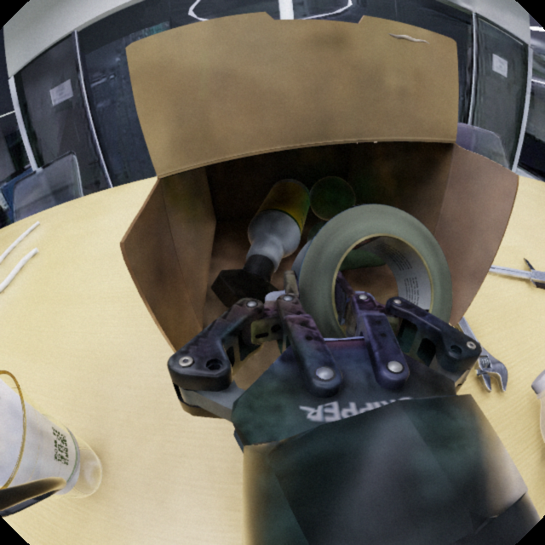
[request] Please report the distance between the lens and the silver caliper located at (x=535, y=276). Give it in inches.
[reply] 9.4
[request] Of the spot at (x=140, y=362) and the spot at (x=94, y=433), which sits deeper in the scene?
[reply] spot at (x=140, y=362)
[request] depth from camera for the bottle located at (x=278, y=242)
Give it in inches.
[reply] 10.8
